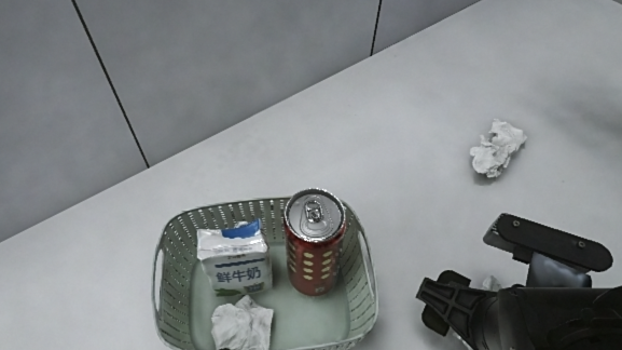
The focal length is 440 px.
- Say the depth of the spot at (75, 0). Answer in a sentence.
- From the viewpoint of this photo, the spot at (75, 0) is 377 mm away.
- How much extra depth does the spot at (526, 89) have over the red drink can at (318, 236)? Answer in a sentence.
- Relative to the red drink can at (318, 236), the spot at (526, 89) is further back by 303 mm.
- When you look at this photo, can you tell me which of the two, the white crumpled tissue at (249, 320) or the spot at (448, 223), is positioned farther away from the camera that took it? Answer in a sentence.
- Comparing the white crumpled tissue at (249, 320) with the spot at (448, 223), the object at greater depth is the spot at (448, 223).
